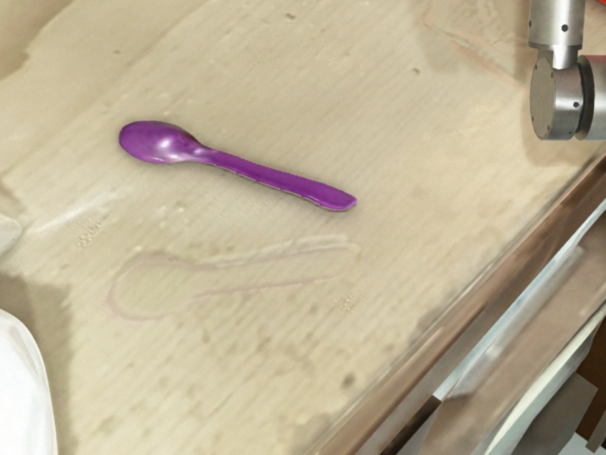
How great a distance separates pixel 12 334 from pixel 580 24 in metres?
0.440

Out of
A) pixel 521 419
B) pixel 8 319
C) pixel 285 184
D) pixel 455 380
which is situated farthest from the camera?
pixel 521 419

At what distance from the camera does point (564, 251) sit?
2190 mm

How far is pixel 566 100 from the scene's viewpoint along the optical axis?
1759 mm

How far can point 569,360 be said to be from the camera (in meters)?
2.504

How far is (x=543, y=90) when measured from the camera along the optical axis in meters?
1.784

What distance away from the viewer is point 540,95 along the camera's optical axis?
179.0 cm

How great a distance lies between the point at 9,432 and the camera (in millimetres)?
1618

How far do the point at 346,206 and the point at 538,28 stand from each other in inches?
8.06

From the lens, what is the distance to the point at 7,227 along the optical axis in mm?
1811

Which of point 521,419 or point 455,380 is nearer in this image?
point 455,380

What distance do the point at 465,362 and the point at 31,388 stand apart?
1.815 feet

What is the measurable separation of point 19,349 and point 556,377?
91.3 centimetres

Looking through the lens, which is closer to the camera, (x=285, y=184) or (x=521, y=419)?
(x=285, y=184)

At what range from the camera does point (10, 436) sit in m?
1.616

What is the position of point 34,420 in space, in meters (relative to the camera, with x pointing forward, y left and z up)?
(1.630, 0.170, -0.122)

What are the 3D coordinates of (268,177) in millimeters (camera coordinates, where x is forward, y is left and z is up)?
(1870, 25, 36)
